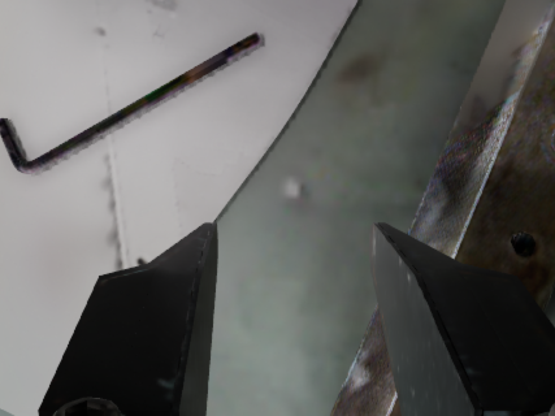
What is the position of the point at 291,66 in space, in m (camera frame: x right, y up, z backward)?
(0.005, 0.054, -0.286)

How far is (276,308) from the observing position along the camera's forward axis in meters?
0.268

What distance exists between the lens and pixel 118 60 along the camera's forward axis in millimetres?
299

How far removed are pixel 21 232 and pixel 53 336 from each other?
0.044 metres

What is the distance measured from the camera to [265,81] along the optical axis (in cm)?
28.6

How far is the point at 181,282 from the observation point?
85 millimetres

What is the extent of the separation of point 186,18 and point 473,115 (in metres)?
0.124

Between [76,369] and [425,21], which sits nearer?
[76,369]

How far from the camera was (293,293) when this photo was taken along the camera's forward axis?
26.8cm

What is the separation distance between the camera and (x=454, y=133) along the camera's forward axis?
24.2 centimetres

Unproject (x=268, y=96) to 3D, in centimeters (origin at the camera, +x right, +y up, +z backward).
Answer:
(-0.3, 4.3, -28.4)

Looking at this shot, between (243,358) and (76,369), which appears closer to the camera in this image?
(76,369)

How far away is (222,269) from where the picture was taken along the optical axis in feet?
0.902

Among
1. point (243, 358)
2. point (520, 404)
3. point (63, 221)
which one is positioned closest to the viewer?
point (520, 404)

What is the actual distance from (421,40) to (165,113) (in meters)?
0.102

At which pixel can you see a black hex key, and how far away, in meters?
(13, 155), 0.293 meters

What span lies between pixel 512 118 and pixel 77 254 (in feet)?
0.540

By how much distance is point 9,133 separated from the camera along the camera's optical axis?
29.6 centimetres
